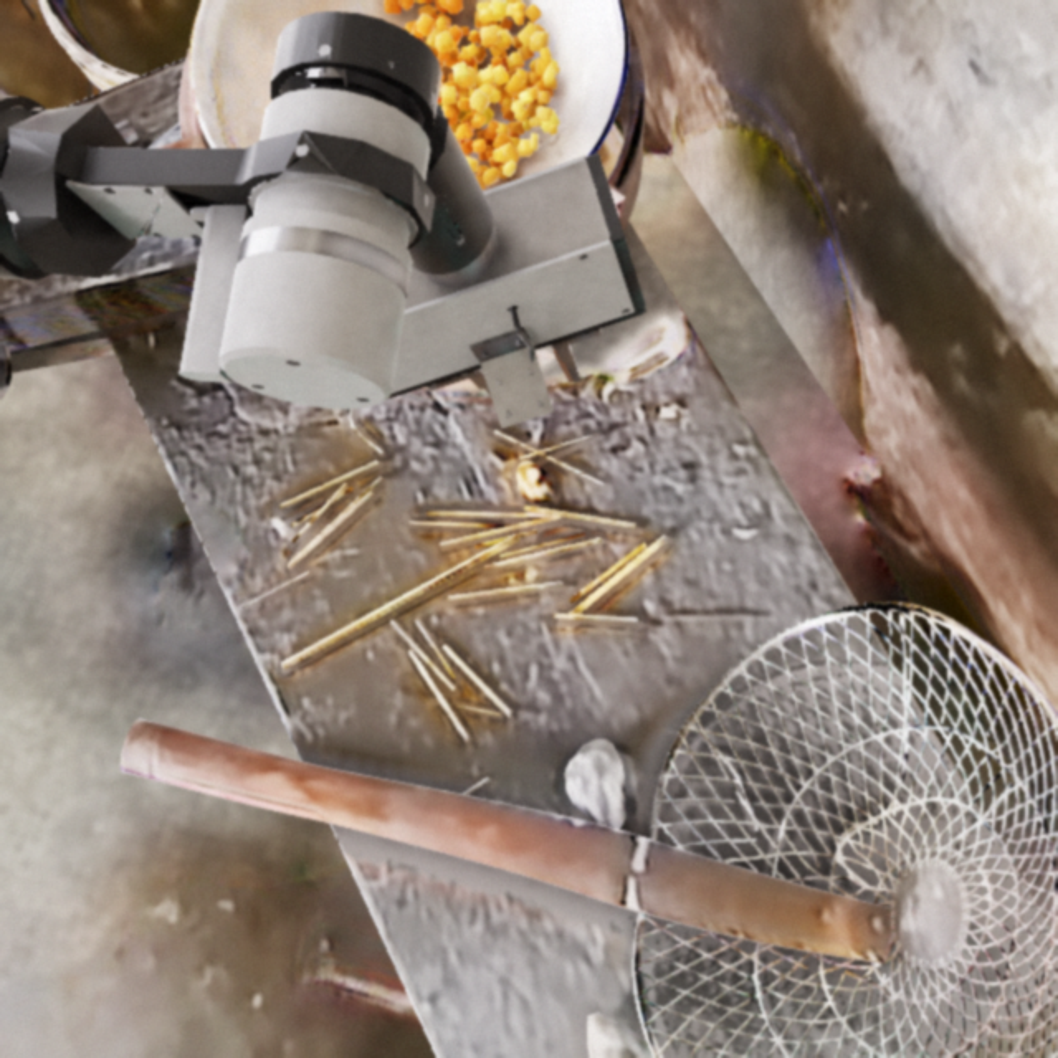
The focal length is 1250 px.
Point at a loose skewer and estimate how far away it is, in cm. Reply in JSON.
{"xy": [306, 653], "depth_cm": 85.0}
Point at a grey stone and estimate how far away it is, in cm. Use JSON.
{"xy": [590, 786], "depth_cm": 80.1}
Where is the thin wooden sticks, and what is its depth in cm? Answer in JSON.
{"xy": [470, 513], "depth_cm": 87.6}
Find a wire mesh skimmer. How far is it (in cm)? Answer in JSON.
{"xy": [468, 830], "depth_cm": 79.0}
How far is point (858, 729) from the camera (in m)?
0.796
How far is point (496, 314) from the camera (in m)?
0.566
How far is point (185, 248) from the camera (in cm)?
85.9
